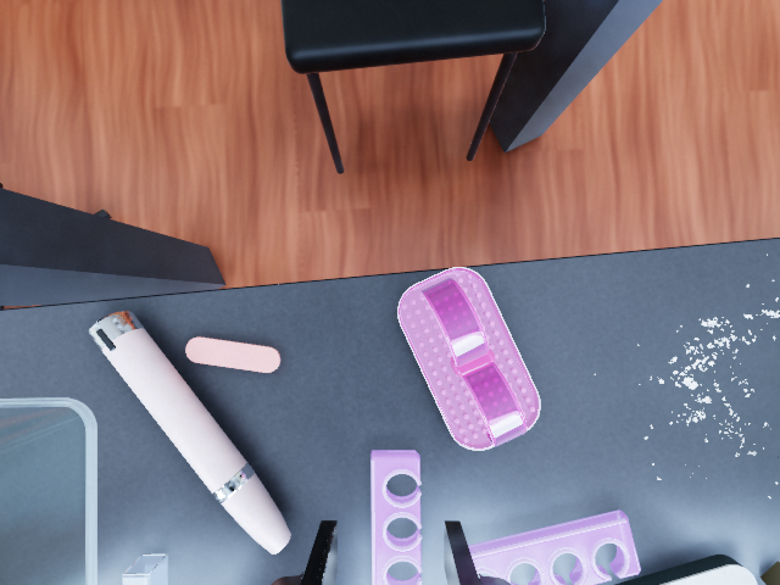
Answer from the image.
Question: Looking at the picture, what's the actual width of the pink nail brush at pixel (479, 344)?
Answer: 4.4 centimeters

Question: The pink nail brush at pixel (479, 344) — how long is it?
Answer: 7.5 centimeters

